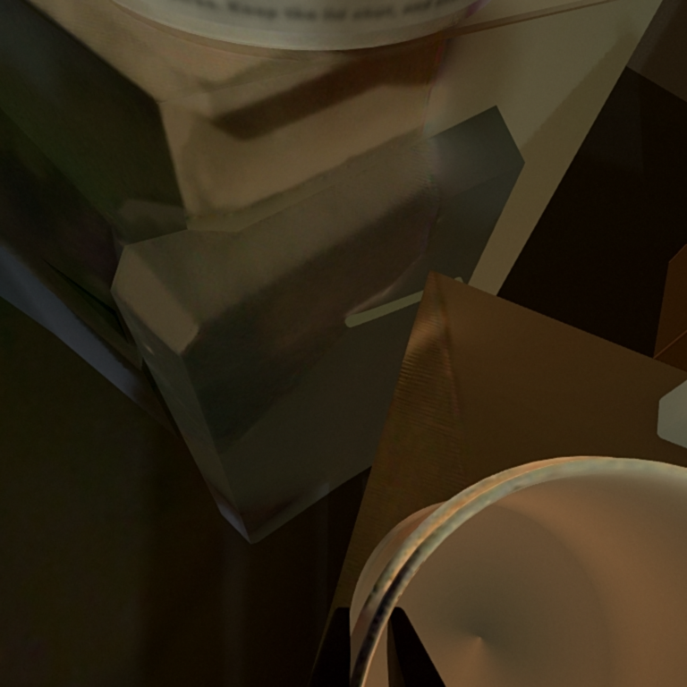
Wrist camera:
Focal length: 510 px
up/down move to align with the grey-green container seen at x=305, y=306 (tool frame): Up: 0.3 centimetres.
left/right shift for the grey-green container seen at x=305, y=306: Left: 3.1 centimetres.
the grey-green container seen at x=305, y=306 depth along approach from the fingertips: 24.4 centimetres.
